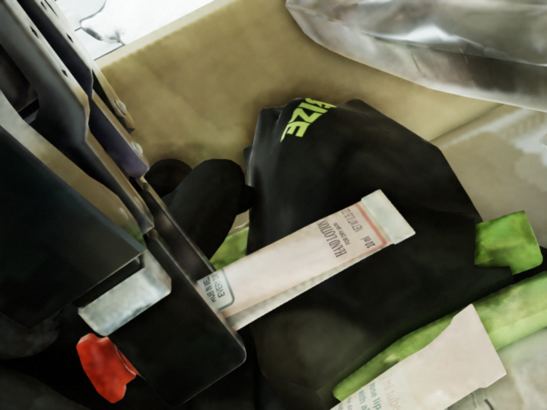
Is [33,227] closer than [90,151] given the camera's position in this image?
Yes

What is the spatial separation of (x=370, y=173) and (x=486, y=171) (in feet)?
0.210

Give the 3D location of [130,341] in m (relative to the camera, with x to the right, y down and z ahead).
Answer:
(-0.031, 0.030, 0.209)

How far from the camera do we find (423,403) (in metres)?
0.220

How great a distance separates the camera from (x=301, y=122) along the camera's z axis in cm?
29.0

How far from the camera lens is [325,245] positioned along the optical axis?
0.736 ft

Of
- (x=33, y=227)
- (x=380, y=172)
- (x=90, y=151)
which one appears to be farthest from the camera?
(x=380, y=172)

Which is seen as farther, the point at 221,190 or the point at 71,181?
the point at 221,190

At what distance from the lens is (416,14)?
0.289 m

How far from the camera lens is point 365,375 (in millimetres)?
241

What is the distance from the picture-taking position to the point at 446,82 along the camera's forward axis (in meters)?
0.290

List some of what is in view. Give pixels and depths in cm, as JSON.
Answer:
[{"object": "pale pink tube", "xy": [277, 272], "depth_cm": 22.0}]

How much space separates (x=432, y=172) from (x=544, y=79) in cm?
4.1

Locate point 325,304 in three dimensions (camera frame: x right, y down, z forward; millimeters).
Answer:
(14, 26, 256)

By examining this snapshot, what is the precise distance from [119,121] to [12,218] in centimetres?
7.8

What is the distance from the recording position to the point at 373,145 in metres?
0.287

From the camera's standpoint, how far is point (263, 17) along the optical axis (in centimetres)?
32.3

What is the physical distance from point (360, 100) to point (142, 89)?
0.245 feet
